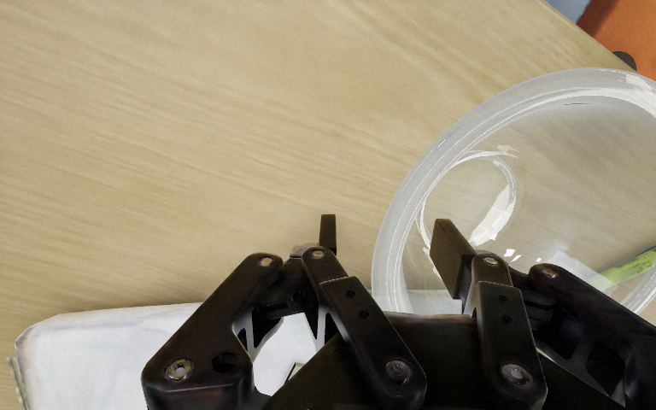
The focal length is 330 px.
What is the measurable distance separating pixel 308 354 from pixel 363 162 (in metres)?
0.14

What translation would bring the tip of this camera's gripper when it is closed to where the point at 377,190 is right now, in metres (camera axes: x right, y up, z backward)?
(0.005, 0.023, -0.050)

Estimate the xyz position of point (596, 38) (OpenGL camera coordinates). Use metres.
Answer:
(0.293, 0.181, -0.364)

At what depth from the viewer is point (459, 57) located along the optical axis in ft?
0.65

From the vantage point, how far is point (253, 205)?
0.21 metres

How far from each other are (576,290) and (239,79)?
7.02 inches

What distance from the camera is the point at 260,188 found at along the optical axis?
209 millimetres

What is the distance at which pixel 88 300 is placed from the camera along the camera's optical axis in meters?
0.22

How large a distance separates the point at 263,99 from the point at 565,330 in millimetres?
175

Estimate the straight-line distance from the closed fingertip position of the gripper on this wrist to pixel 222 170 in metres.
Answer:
0.10

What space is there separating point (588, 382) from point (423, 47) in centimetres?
17.3

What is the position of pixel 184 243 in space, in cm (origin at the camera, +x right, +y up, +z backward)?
(-9.2, -2.5, -21.5)

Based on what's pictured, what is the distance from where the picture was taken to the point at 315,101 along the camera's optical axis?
194 mm

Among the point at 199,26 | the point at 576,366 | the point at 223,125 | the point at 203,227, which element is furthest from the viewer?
the point at 203,227

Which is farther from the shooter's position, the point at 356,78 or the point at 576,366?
the point at 356,78

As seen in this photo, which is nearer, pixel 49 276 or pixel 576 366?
pixel 576 366

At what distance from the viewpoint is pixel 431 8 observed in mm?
185

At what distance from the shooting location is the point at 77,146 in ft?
0.60

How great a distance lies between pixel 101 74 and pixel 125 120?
2.4cm

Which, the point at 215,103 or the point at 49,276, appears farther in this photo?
the point at 49,276

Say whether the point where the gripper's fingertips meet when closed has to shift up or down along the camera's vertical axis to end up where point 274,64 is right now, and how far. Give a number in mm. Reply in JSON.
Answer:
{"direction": "up", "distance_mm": 90}

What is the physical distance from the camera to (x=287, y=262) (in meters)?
0.13

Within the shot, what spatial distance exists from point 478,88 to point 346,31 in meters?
0.09

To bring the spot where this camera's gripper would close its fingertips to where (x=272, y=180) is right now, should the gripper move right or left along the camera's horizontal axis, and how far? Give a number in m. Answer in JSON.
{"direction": "left", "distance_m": 0.063}

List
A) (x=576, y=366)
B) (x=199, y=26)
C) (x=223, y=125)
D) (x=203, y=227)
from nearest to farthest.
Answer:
(x=576, y=366) → (x=199, y=26) → (x=223, y=125) → (x=203, y=227)

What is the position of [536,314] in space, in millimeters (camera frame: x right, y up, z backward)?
(75, -39, -119)

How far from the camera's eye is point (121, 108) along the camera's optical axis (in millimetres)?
179
